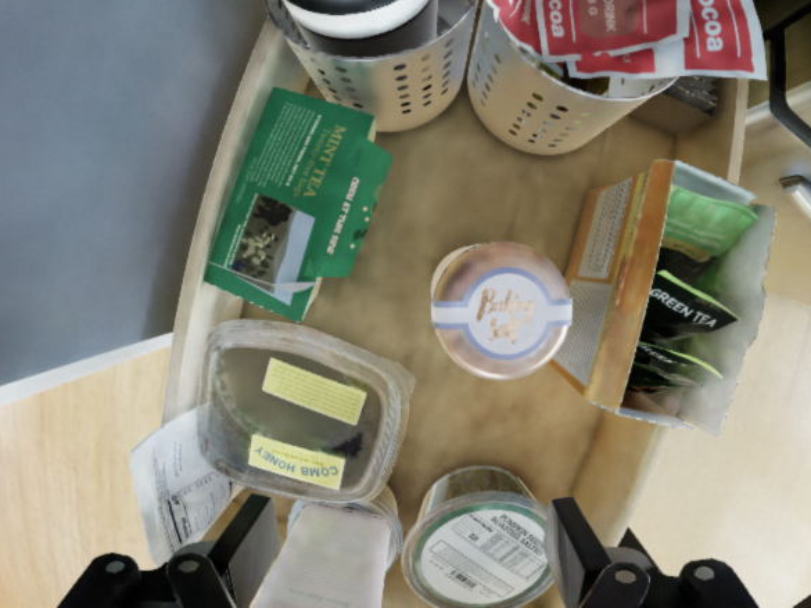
**What is the remaining forward travel for the fingers to reach the green box at pixel (305, 237)? No need to be exact.**
12 centimetres

**How far away along the pointing direction is the perforated metal container at pixel (505, 71) from the gripper fingertips? No need to be exact.**
10 centimetres

**Estimate the sideways and vertical offset of the red packet at pixel (588, 10) from the gripper's line of sight. No need to be exact.**
right 9 centimetres, then up 22 centimetres

**Estimate the gripper-frame move that brings the fingertips to the small can at pixel (496, 322). No need to be exact.**
right 4 centimetres, then up 5 centimetres, then forward 7 centimetres

**Along the gripper's axis, how far is the red packet at pixel (588, 10) ahead of the jaws? No need to be exact.**
8 centimetres

